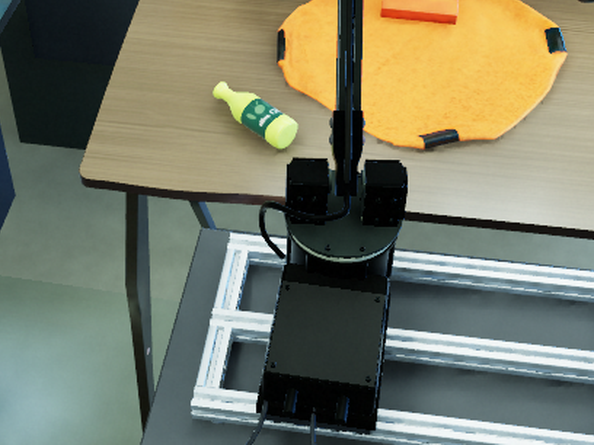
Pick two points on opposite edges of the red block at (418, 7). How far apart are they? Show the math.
True size ~ 8.5 cm
Endpoints: (381, 4), (456, 12)
Size in pixels = sqrt((456 - 381)**2 + (12 - 4)**2) = 75 px
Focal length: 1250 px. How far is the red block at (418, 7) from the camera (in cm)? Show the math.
Depth = focal length * true size / size in pixels = 1250 * 8.5 / 75 = 141.7 cm
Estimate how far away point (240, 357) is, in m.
1.096
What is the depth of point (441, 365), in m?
1.077
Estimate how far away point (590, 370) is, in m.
1.047
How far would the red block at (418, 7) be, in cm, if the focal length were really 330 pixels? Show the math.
Depth = focal length * true size / size in pixels = 330 * 8.5 / 75 = 37.4 cm
